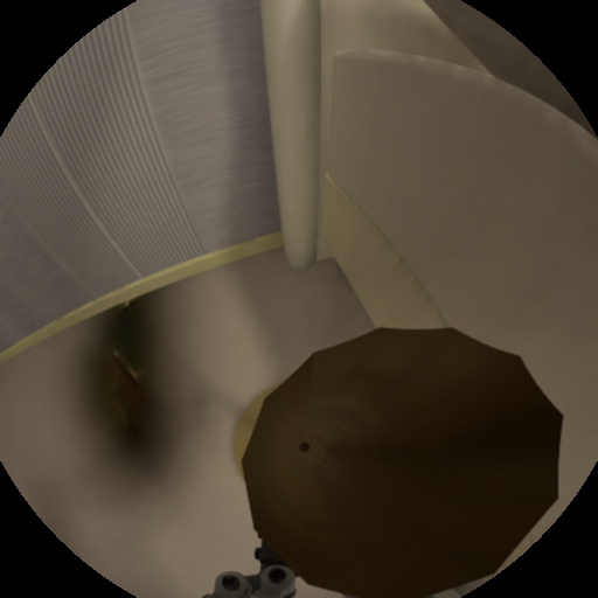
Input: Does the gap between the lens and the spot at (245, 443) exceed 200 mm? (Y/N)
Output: Y.
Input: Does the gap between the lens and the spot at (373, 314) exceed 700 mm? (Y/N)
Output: N.
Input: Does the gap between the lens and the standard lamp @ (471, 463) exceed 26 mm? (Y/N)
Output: N.
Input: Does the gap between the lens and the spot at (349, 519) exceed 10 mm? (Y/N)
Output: Y.
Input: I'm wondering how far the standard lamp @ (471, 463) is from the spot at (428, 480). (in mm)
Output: ~8 mm.
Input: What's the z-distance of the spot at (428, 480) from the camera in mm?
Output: ~18 mm.
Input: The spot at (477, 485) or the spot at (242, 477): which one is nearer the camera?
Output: The spot at (477, 485).
